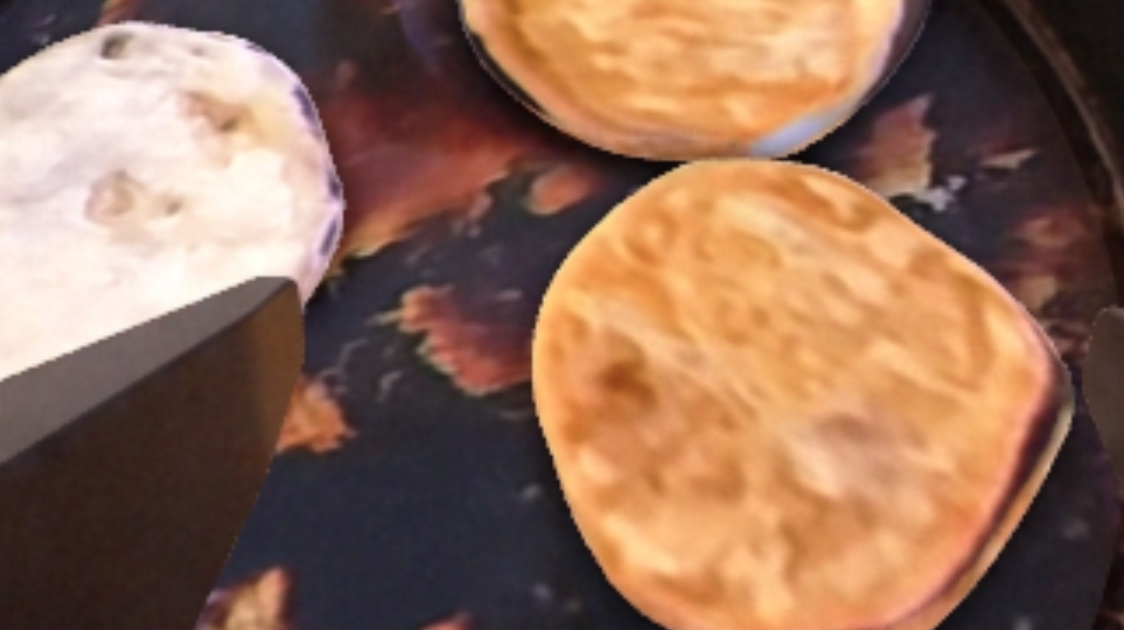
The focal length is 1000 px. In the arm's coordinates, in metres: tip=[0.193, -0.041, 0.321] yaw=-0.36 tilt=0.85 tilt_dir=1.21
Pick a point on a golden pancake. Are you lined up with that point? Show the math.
Golden pancake: pixel (838, 425)
Spot straight below the gripper: (620, 590)
Offset right in the picture ≈ 0.073 m
Offset up in the picture ≈ 0.055 m
Picture right, in the arm's axes = (cos(yaw), sin(yaw)) = (cos(-0.36), sin(-0.36)) = (0.936, -0.352)
Picture up, in the arm's axes = (-sin(yaw), cos(yaw)) = (0.352, 0.936)
Move = offset right × picture right + offset up × picture up = 0.073 × (0.936, -0.352) + 0.055 × (0.352, 0.936) = (0.088, 0.026) m
New position = tip + move = (0.193, -0.041) + (0.088, 0.026) = (0.281, -0.015) m
Length of the move = √(0.088² + 0.026²) = 0.092 m
Lined up (within 0.02 m)? 0.092 ≥ 0.02, so no
